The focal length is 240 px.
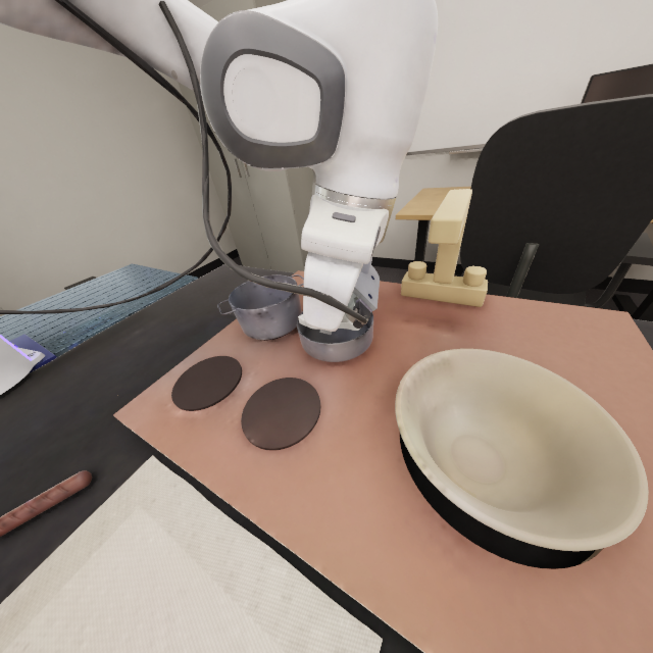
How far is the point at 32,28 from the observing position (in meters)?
0.191

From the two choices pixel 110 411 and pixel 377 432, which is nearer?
pixel 377 432

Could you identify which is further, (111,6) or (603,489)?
(111,6)

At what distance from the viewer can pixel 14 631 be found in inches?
8.23

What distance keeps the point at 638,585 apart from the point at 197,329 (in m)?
0.657

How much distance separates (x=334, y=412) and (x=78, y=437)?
0.389 metres

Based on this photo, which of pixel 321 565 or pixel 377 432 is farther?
pixel 377 432

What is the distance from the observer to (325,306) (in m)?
0.232

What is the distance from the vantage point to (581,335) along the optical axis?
0.342 m

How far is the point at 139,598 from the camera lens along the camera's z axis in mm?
215

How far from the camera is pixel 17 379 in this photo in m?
0.468

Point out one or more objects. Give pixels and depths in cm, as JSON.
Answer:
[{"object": "brown sausage", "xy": [7, 519], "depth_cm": 26.5}, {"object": "bowl", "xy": [534, 445], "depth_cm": 25.2}]

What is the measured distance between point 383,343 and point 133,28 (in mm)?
431

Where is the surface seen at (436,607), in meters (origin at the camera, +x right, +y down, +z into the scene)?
(0.075, 0.193, 0.166)

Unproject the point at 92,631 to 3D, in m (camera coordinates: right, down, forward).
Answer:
(-0.197, 0.256, 0.203)

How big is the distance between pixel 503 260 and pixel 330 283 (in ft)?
3.337

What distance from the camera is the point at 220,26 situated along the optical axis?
6.36 inches

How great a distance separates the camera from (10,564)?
0.248 meters
